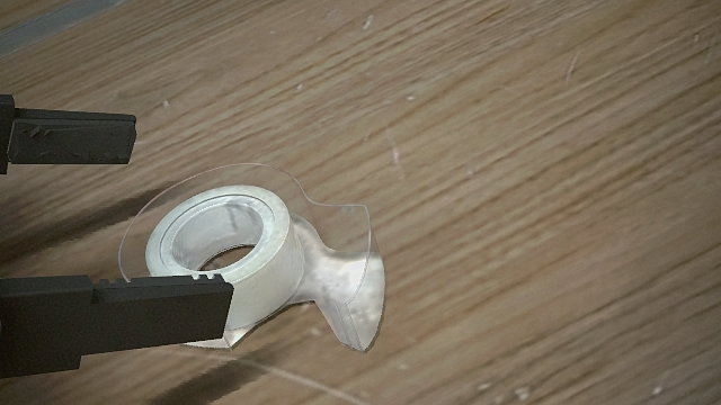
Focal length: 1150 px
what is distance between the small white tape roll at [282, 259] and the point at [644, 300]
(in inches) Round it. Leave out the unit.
4
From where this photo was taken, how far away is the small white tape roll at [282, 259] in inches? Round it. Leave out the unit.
13
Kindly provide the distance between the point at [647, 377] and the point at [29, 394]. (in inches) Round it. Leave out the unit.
7
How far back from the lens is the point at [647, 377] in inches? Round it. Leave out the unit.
11
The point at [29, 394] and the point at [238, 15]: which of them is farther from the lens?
point at [238, 15]
